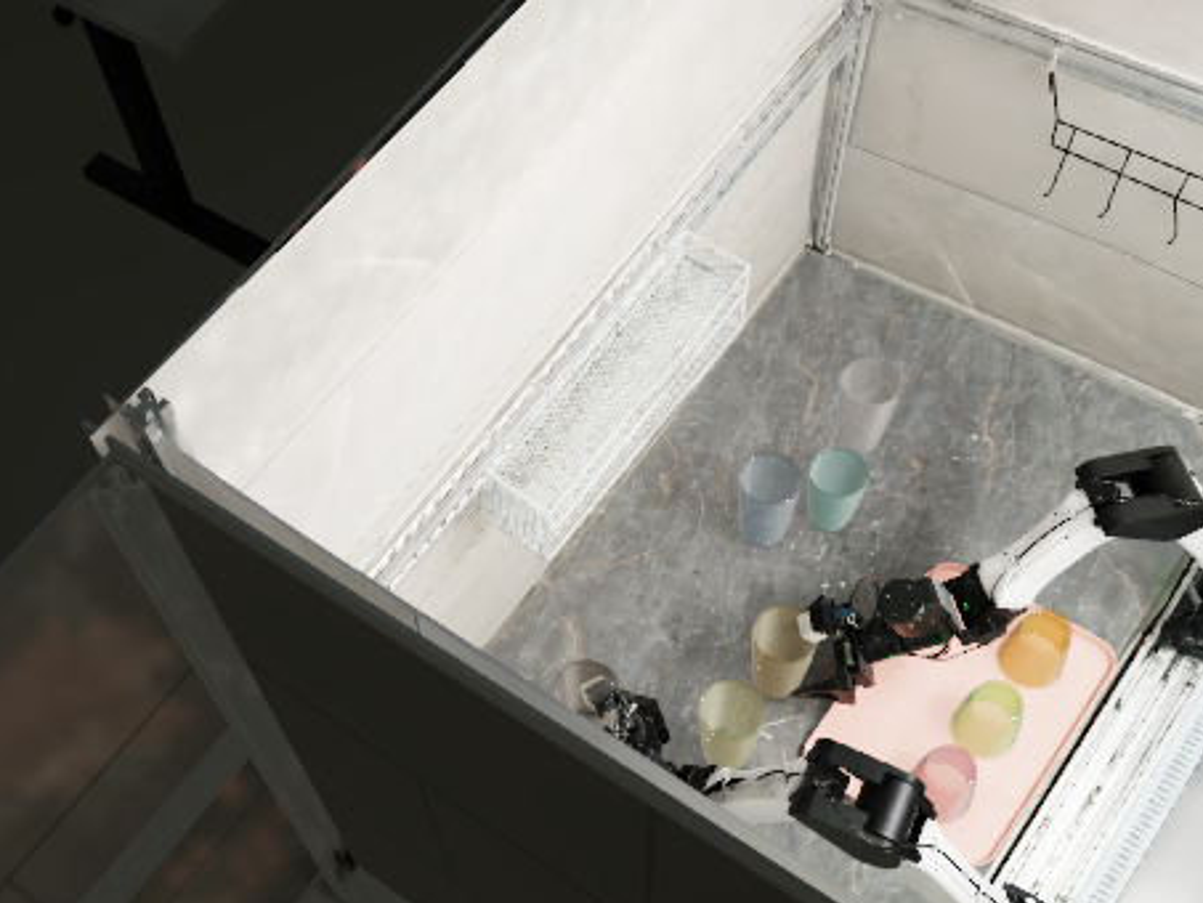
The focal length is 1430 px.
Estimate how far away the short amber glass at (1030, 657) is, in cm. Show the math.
True span ≈ 11.0 cm
Edges: (1021, 685), (1047, 608)
Apparent span = √((1047 - 1021)² + (685 - 608)²) = 81 px
Distance from the camera = focal length · true span / apparent span = 1430 · 11.0 / 81 = 194.2 cm
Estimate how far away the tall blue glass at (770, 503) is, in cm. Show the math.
True span ≈ 14.0 cm
Edges: (770, 451), (770, 546)
Apparent span = 546 - 451 = 95 px
Distance from the camera = focal length · true span / apparent span = 1430 · 14.0 / 95 = 210.7 cm
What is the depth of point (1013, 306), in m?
2.21
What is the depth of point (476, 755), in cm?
113.1
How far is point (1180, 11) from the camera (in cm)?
167.8
